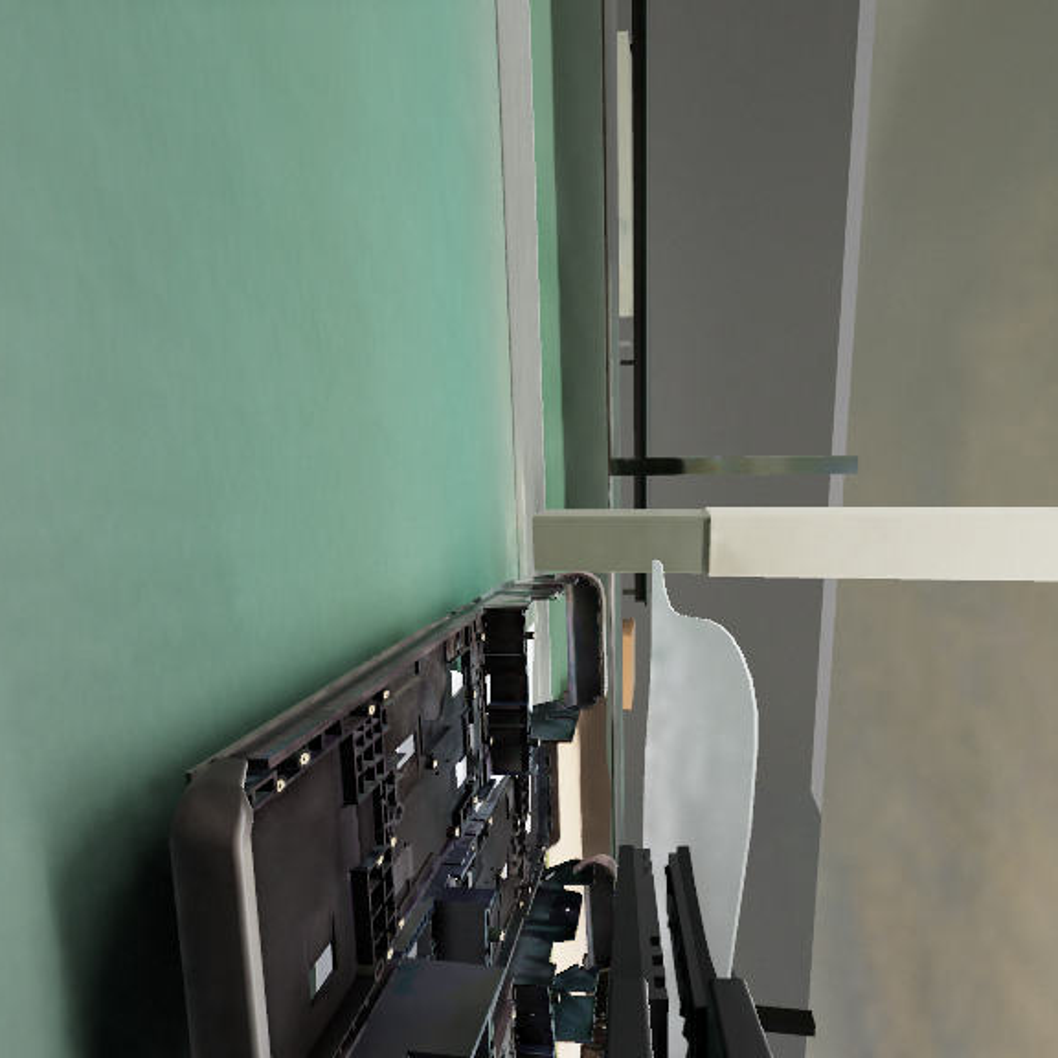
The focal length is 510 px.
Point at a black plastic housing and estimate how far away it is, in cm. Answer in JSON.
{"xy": [322, 844], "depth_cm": 11.3}
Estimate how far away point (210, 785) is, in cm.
8.2
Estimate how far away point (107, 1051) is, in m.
0.085
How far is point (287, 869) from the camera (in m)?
0.102
